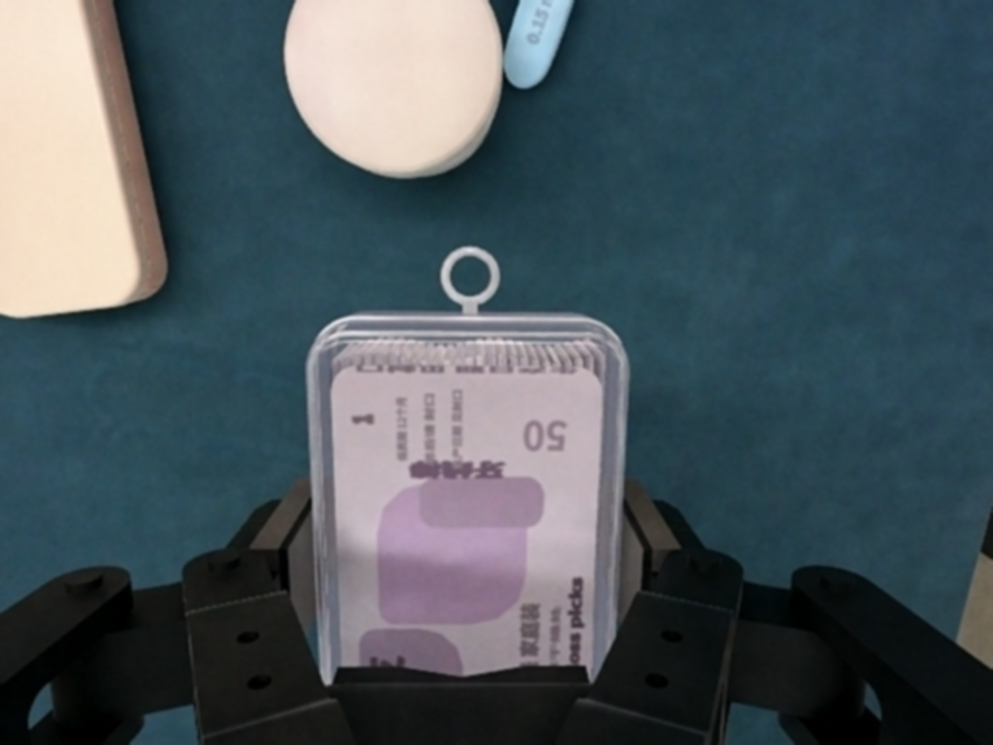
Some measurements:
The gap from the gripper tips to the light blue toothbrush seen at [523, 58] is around 5.5 in.
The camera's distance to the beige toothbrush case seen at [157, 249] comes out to 8.7 in.
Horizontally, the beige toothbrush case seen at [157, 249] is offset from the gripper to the left.
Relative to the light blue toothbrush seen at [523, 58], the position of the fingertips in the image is lower.
